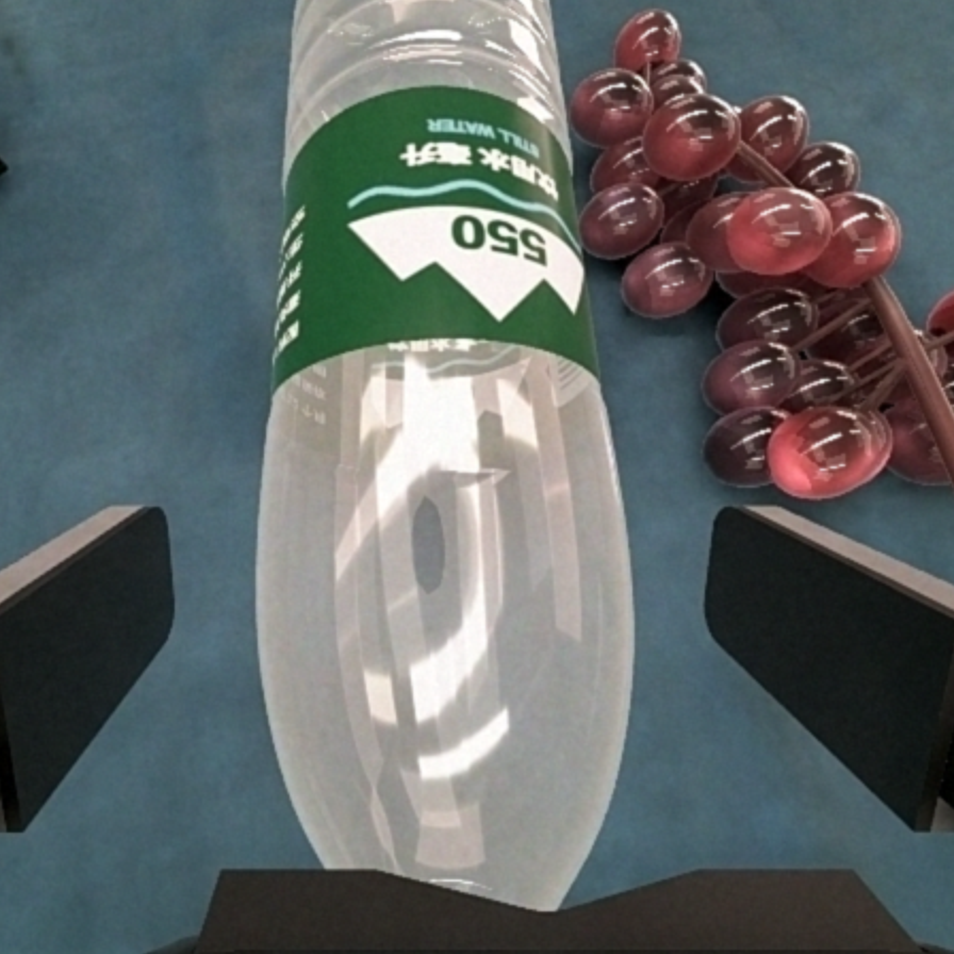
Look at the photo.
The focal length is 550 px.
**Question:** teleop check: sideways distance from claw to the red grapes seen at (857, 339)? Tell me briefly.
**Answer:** 10.6 cm right to line up with the red grapes seen at (857, 339).

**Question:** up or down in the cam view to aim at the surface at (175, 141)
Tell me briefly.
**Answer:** Up, as the camera sees it.

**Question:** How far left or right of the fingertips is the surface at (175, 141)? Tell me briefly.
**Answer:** 7.7 cm left.

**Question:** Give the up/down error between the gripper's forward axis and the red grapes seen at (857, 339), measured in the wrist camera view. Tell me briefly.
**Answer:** Move 3.5 cm up.

